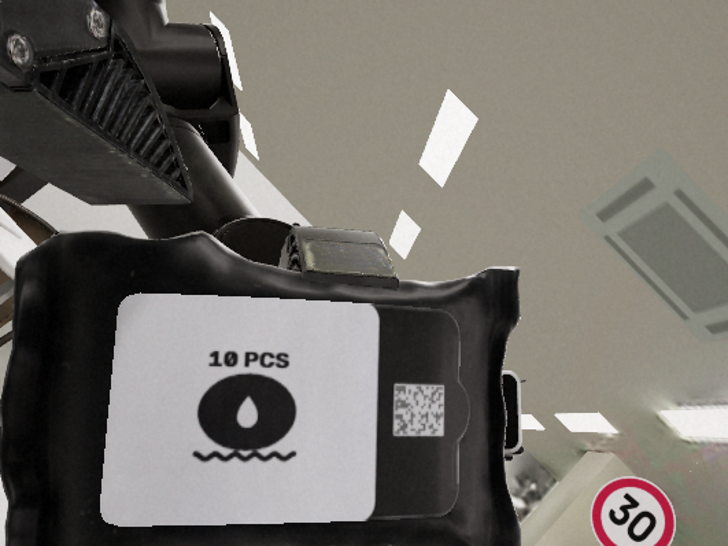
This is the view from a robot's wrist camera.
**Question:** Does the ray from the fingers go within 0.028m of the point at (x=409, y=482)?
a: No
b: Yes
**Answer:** a

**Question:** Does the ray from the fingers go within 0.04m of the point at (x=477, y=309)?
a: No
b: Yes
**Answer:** a

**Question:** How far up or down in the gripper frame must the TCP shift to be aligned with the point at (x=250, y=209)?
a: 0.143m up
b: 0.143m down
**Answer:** a

